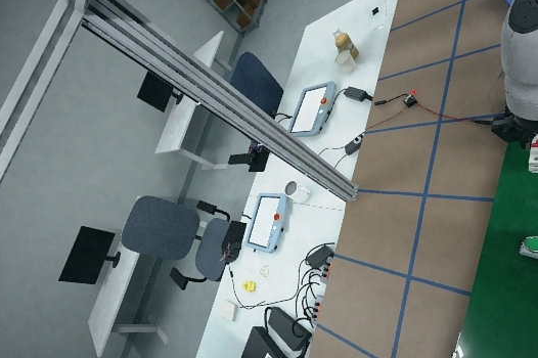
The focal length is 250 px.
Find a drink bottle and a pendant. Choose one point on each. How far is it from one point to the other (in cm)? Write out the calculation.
Drink bottle: at (343, 38), depth: about 114.4 cm
Pendant: at (265, 224), depth: about 125.7 cm
Gap in the image plane: about 94.5 cm
Depth gap = 125.7 - 114.4 = 11.3 cm
Straight-line distance = sqrt(gap in the image plane^2 + depth gap^2) = sqrt(94.5^2 + 11.3^2) = 95.2 cm
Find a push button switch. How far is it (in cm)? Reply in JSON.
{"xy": [531, 243], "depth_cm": 46.3}
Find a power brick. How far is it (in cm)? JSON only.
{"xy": [281, 318], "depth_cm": 99.0}
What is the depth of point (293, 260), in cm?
109.4
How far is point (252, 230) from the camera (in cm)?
132.0
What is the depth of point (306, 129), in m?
1.276
